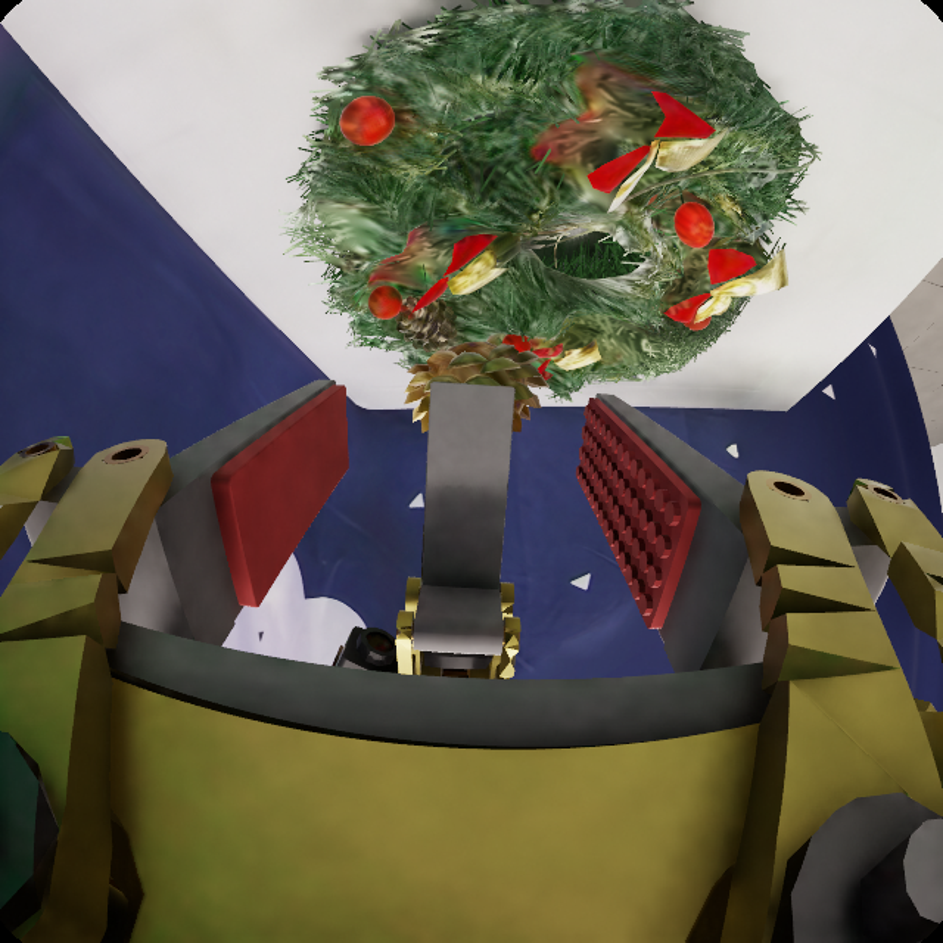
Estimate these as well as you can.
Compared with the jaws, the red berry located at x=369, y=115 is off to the left.
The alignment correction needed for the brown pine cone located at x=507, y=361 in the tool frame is 0.5 inches right and 0.5 inches up.
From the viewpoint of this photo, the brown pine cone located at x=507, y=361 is 5.0 inches away.
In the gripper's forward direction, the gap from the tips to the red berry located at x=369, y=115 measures 2.9 inches.
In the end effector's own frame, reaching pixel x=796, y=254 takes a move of 9.9 inches right, 3.5 inches up and 7.8 inches forward.
